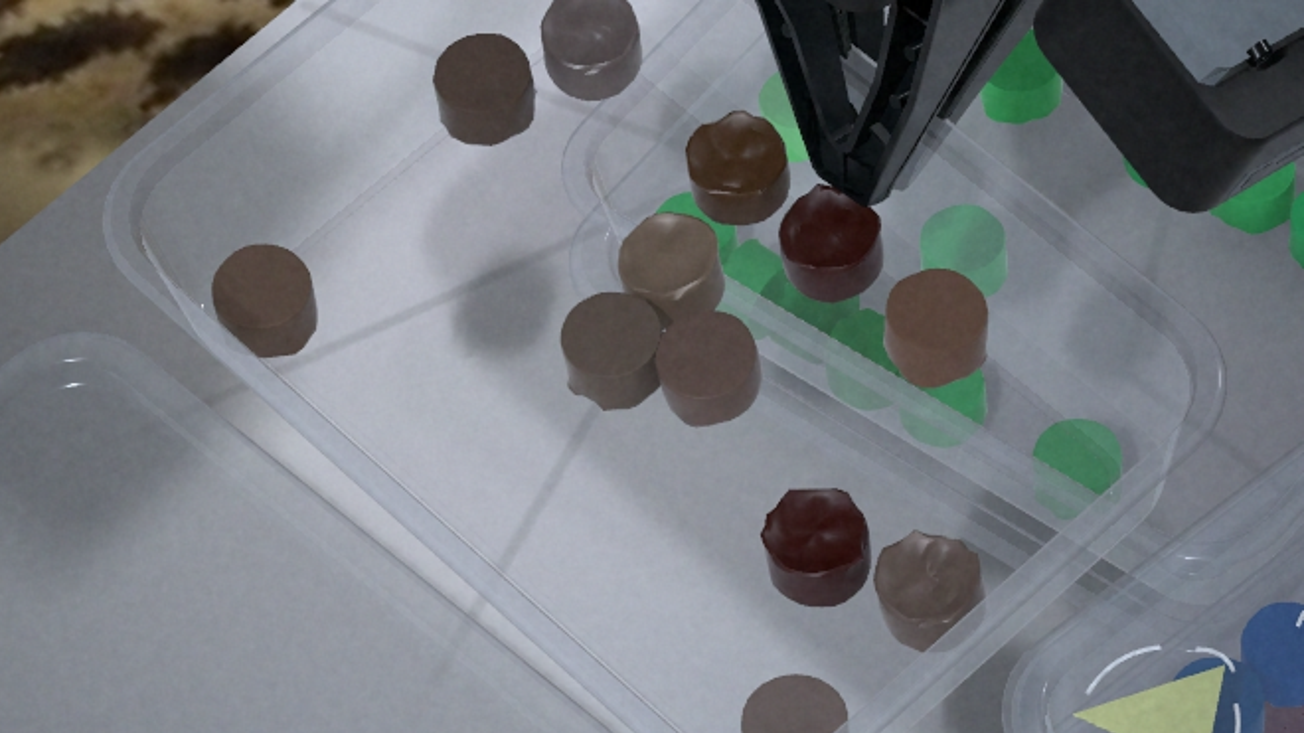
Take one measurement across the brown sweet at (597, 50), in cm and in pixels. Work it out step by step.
Actual size ≈ 1.8 cm
Edges: (543, 50), (642, 50)
Apparent size = 642 - 543 = 99 px
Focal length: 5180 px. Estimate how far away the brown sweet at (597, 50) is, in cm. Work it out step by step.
Distance from the camera = focal length × actual size / apparent size = 5180 × 1.8 / 99 = 94.2 cm
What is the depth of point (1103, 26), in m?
0.783
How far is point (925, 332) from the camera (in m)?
0.877
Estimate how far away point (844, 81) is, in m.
0.884
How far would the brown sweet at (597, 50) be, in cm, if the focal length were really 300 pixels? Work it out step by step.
Distance from the camera = focal length × actual size / apparent size = 300 × 1.8 / 99 = 5.5 cm
